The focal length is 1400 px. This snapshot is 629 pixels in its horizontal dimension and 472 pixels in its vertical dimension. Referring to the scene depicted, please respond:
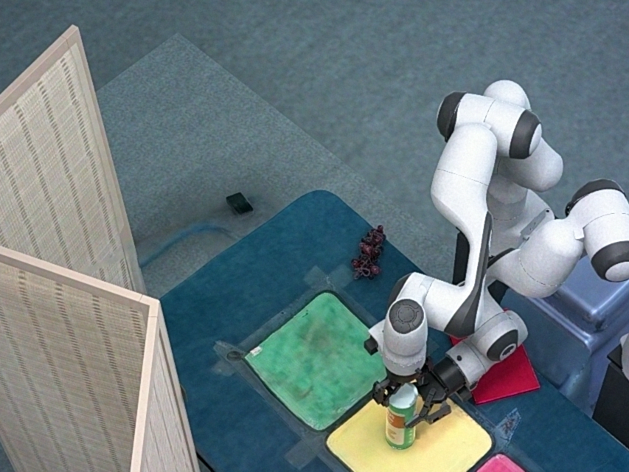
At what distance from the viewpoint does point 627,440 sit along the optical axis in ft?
11.337

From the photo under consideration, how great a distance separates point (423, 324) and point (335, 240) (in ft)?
2.643

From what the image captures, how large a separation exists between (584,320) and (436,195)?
74.5cm

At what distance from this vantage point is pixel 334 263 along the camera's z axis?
3468 millimetres

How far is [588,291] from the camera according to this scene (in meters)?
3.370

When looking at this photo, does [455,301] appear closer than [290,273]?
Yes

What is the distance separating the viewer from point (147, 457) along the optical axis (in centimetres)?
221.4

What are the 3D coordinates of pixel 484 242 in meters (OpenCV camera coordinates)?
(0.337, 0.012, 2.789)

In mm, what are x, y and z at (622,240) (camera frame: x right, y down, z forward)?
(595, 8, 2708)

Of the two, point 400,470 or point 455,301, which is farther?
point 400,470

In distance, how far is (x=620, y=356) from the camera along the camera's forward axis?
3.294 m

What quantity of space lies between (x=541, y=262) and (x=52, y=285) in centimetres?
98.6

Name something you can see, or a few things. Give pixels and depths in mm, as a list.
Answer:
- black adapter (239, 207): 4438 mm
- folding screen (49, 295): 2383 mm
- green towel (301, 332): 3357 mm
- green chip can (407, 437): 3135 mm
- mat (304, 417): 3231 mm

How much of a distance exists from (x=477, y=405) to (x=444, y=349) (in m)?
0.166

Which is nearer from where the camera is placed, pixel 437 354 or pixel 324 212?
pixel 437 354

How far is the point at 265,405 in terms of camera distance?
3257mm

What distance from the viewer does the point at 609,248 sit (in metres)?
2.703

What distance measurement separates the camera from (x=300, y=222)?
3539mm
